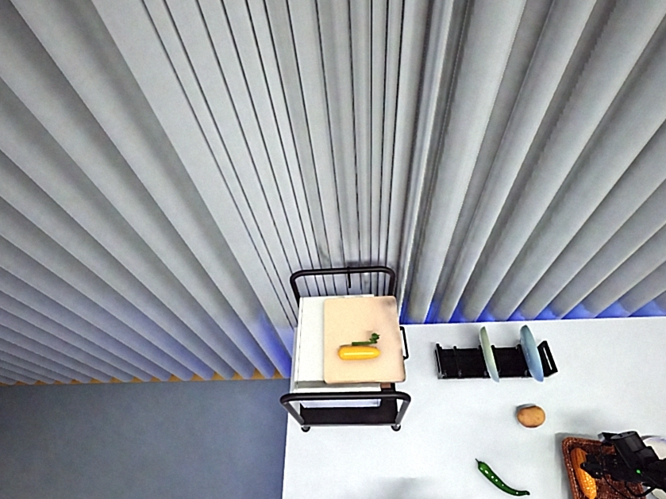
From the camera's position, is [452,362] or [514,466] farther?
[452,362]

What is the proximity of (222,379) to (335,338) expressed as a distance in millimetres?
1365

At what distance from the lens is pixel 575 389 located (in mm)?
1169

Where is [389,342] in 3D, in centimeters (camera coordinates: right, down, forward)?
(16.9, 28.9, 99.1)

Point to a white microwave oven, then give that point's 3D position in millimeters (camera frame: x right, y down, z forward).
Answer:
(306, 382), at (-78, 400, 956)

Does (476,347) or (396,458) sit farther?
(476,347)

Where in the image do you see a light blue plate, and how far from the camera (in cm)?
(533, 363), 108.2 cm

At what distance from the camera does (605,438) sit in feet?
2.948

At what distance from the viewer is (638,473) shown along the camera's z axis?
0.811 m

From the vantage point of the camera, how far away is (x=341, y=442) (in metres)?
1.128

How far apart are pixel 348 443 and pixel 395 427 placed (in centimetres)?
17.4

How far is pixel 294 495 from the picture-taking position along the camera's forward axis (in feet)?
3.424

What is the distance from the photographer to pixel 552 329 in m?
1.310

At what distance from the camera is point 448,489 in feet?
3.349

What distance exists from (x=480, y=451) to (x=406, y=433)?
0.244 meters

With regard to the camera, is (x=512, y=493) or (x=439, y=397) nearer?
(x=512, y=493)

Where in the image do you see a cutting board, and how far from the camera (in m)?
(344,313), 1.061 m

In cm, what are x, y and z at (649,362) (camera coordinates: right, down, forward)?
(114.5, 42.4, 120.3)

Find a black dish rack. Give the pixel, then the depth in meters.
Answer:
[464,369], 1.234 meters

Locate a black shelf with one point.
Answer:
(306, 417)

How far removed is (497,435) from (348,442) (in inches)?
19.79

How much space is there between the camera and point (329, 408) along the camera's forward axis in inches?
43.40
